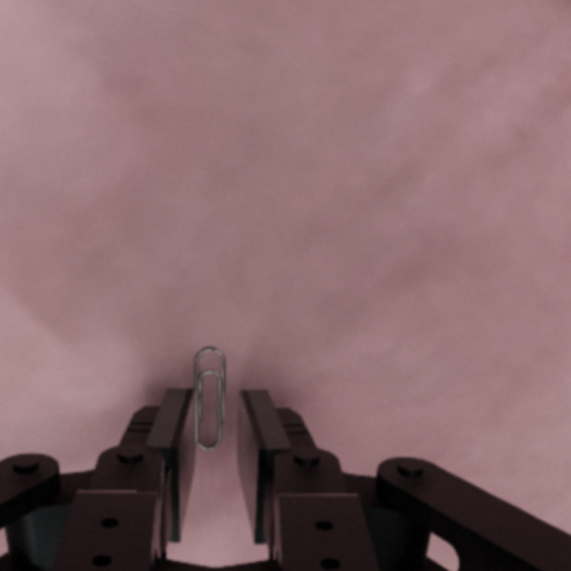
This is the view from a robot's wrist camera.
Ranking the spot at (46, 476) and the spot at (290, 547) by distance from the camera, which comes out farther? The spot at (46, 476)
Can you tell how far the spot at (295, 476) is from the camera? ~105 millimetres
For this image, determine the depth of the spot at (41, 481). ~97 millimetres
What's the camera's distance to the spot at (122, 453)? ~107 millimetres
Which sits further from the lens, the spot at (107, 520) or the spot at (410, 499)? The spot at (410, 499)
How far are the spot at (46, 476) and the spot at (295, 476) from each other? ~43 millimetres
In the actual world, the spot at (410, 499) is how far from the spot at (122, 453)? ~51 millimetres
Say how far the spot at (290, 547) is from the spot at (41, 481). ~47 millimetres
